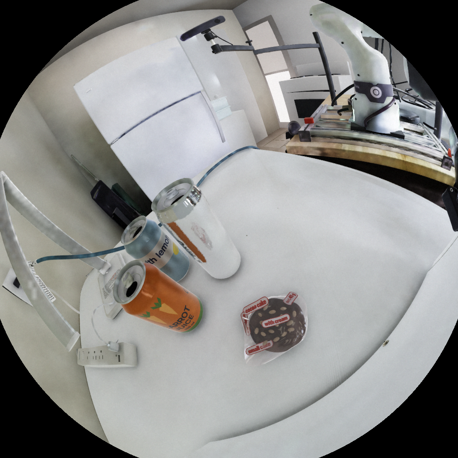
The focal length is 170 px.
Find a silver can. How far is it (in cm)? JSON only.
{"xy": [196, 230], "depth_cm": 17.6}
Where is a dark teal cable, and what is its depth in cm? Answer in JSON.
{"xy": [40, 260], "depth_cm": 20.0}
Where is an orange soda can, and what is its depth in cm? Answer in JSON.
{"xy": [158, 303], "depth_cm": 15.3}
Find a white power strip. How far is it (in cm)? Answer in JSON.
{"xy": [117, 358], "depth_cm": 18.0}
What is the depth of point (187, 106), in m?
0.879
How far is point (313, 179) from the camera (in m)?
0.329
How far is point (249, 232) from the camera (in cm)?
30.0
